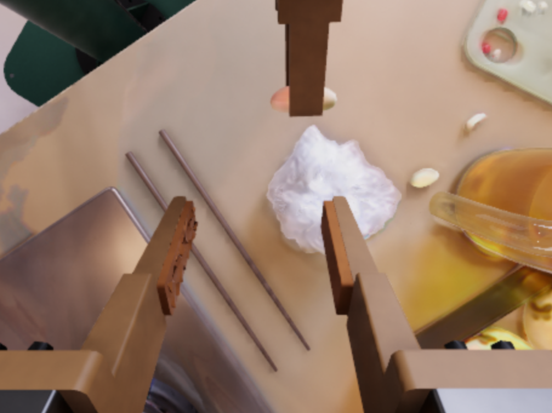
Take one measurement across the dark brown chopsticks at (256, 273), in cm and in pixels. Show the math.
Actual size: about 24.1 cm
Opposite edges: (160, 129), (308, 351)
Size in pixels = sqrt((308 - 160)^2 + (351 - 129)^2) = 267 px
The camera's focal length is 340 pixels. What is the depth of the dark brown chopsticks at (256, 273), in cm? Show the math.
Distance from the camera = focal length * actual size / size in pixels = 340 * 24.1 / 267 = 30.7 cm
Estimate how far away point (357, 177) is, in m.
0.269
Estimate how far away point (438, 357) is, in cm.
5.5
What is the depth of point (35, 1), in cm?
49.9
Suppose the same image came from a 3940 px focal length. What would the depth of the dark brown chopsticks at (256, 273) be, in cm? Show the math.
Distance from the camera = focal length * actual size / size in pixels = 3940 * 24.1 / 267 = 355.6 cm
